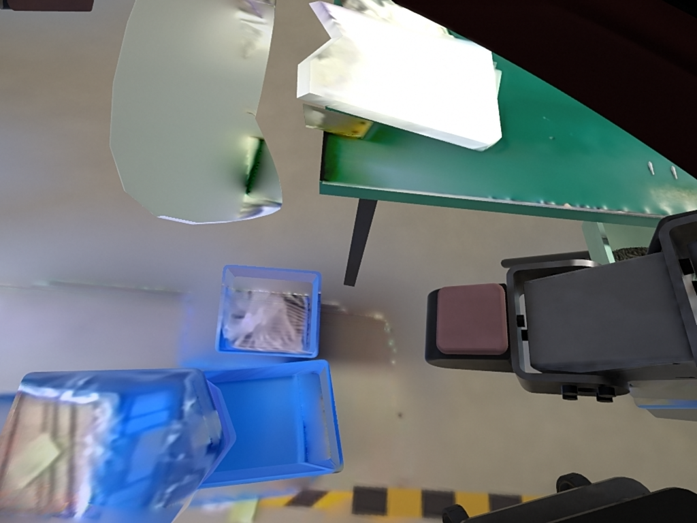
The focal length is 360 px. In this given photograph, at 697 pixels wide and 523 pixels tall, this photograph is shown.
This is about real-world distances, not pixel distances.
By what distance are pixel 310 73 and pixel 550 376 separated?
2.125 feet

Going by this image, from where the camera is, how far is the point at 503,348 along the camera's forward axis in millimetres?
103

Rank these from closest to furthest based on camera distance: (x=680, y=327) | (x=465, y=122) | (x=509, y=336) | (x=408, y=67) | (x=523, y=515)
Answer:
(x=680, y=327), (x=509, y=336), (x=465, y=122), (x=408, y=67), (x=523, y=515)

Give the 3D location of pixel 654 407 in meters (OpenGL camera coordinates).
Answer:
(0.965, -0.461, -1.143)

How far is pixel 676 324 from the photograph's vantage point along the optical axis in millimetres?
83

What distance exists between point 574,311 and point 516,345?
0.059 feet

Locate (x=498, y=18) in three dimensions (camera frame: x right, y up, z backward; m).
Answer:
(0.008, 0.013, -0.020)

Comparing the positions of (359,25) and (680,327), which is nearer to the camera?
(680,327)

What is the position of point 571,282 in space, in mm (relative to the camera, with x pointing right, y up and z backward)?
(64, -6, -104)

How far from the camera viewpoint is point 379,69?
64.2 cm

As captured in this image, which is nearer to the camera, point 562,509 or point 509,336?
point 509,336

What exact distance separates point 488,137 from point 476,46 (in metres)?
0.22

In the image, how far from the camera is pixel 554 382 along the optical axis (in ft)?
0.32

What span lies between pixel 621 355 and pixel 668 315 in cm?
1.4

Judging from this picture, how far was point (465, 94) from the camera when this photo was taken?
633mm

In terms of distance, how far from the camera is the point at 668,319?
8.4 cm

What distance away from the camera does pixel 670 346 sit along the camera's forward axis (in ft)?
0.27

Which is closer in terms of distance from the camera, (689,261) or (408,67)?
(689,261)

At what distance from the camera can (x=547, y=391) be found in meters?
0.11

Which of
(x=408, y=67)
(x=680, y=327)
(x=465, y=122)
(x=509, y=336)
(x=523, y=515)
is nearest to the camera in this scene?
(x=680, y=327)

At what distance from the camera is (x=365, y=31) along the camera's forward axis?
26.71 inches

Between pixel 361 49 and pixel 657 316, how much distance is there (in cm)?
70.0
